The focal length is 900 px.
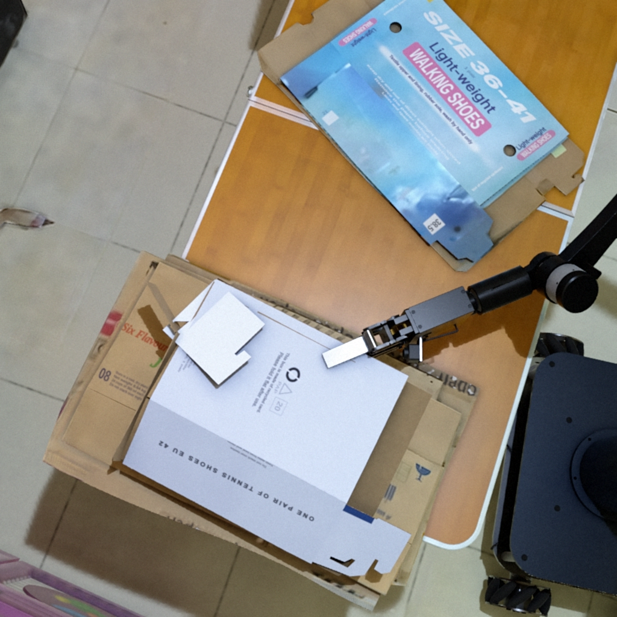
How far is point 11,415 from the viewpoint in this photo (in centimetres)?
208.9

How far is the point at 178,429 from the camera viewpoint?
1.263m

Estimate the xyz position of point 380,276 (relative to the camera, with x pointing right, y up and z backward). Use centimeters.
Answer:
(12.0, 5.3, -149.7)

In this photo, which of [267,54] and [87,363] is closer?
[87,363]

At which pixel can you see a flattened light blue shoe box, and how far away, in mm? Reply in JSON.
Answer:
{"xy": [340, 68], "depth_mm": 1575}

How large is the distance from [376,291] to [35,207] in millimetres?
1093

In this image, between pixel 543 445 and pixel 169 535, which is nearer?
pixel 543 445

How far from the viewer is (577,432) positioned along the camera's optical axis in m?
1.904

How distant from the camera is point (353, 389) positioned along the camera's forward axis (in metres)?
1.278

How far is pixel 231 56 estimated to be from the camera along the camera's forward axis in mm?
2358

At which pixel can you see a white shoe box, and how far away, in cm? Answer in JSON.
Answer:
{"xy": [295, 438], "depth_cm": 125.7}

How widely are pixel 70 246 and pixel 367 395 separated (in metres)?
1.170

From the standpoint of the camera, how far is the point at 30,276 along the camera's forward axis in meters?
2.173

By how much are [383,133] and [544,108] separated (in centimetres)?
29.3

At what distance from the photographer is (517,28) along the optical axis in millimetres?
1633

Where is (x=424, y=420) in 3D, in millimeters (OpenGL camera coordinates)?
(182, -176, -1409)

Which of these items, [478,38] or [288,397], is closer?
[288,397]

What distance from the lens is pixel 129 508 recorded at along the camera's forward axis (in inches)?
80.95

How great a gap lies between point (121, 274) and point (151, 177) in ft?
0.862
